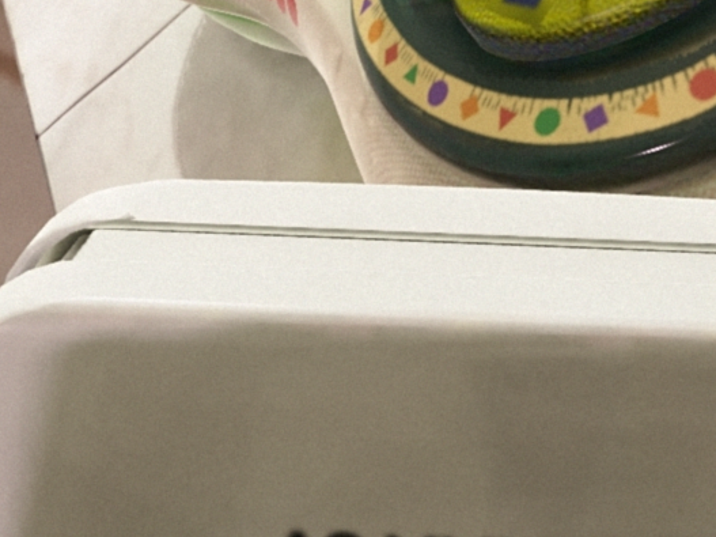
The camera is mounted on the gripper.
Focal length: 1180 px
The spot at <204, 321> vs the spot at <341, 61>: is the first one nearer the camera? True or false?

true

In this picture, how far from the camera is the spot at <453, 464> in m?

0.058

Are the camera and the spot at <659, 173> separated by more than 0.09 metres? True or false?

true

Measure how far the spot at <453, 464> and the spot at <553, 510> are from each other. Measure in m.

0.006

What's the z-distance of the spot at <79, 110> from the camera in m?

0.513

